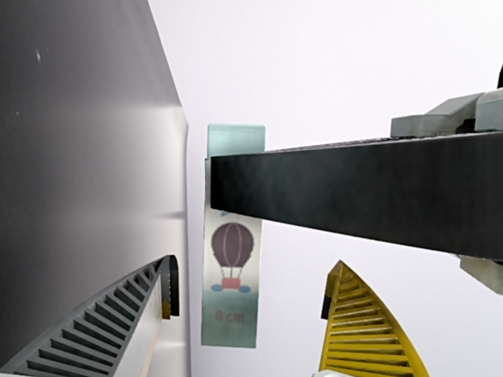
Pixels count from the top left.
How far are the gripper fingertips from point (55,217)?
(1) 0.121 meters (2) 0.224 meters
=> 1
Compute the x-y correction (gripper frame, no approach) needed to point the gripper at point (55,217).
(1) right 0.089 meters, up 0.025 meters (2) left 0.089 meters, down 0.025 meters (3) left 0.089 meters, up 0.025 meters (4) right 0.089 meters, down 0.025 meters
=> 2
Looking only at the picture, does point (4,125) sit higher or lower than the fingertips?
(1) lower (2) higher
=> 2
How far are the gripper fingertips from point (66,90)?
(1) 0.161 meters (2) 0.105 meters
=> 1
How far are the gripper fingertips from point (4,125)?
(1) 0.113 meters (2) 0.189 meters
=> 1
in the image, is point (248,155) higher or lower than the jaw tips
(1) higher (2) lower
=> 1
